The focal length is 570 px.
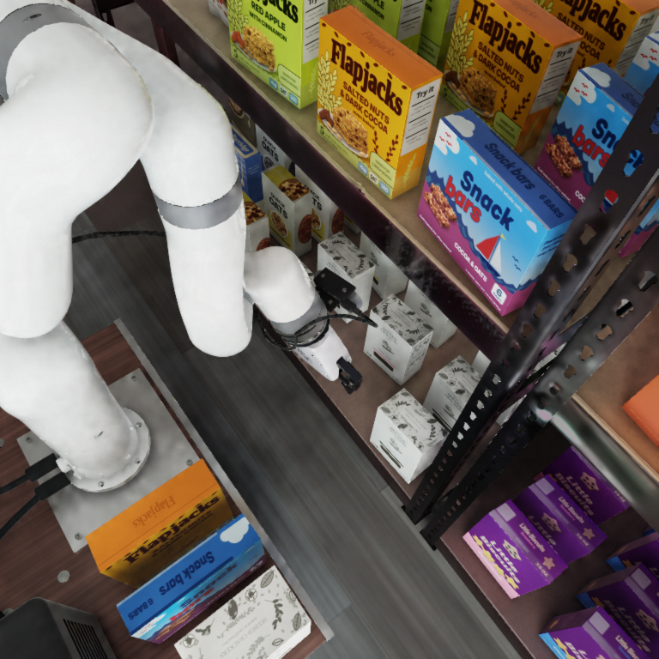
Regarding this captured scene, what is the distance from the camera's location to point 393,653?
1069 mm

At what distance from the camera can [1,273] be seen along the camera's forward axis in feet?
1.49

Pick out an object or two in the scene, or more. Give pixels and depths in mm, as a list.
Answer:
- blue box (477, 185): 542 mm
- white box (400, 350): 1170 mm

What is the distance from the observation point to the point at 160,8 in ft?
3.05

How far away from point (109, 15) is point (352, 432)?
107.9 centimetres

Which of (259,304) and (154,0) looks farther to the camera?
(154,0)

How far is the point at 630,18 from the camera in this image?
2.137ft

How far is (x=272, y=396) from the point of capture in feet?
4.39

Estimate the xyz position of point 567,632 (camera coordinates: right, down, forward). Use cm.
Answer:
(38.2, 48.7, 90.7)

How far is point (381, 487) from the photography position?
4.050 feet

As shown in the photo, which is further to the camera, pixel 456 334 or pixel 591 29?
pixel 456 334

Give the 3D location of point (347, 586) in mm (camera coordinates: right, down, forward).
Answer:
(35, 513, 1127)

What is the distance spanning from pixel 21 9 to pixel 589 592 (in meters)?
1.14

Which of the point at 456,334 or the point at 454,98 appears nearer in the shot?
the point at 454,98

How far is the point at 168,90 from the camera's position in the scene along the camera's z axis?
49.3 cm

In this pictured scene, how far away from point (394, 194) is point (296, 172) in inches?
29.19

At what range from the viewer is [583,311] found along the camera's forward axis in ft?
1.98

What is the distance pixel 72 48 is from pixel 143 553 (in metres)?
0.53
